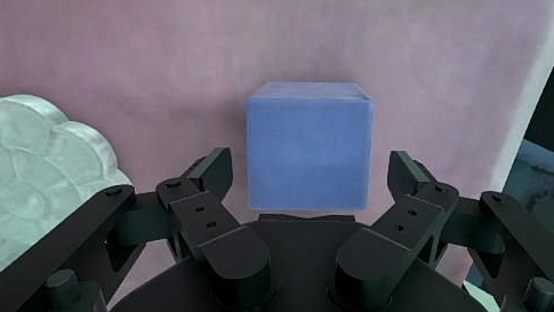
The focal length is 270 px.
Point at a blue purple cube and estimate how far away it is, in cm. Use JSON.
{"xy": [289, 143], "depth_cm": 15.4}
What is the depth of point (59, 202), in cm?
23.2
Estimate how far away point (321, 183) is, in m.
0.163
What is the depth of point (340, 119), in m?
0.149
